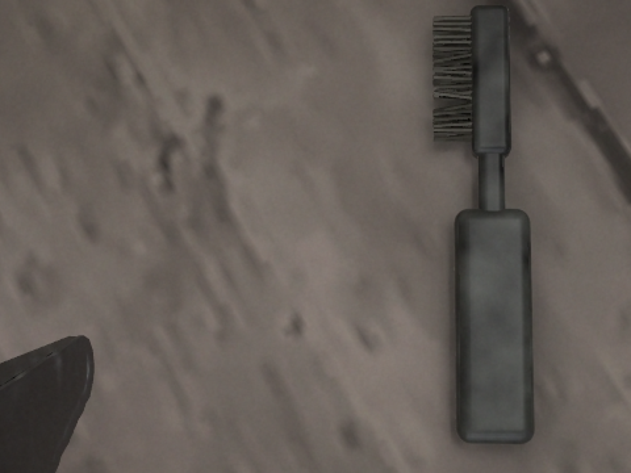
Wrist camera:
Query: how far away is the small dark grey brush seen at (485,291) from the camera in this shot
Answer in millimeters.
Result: About 215mm.
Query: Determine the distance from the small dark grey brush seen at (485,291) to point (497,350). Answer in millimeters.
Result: About 13mm.
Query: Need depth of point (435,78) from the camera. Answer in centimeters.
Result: About 22.5cm.
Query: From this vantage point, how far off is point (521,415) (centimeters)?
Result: About 21.0cm.
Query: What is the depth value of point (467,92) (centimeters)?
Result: About 22.5cm.
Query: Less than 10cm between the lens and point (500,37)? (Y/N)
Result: N.
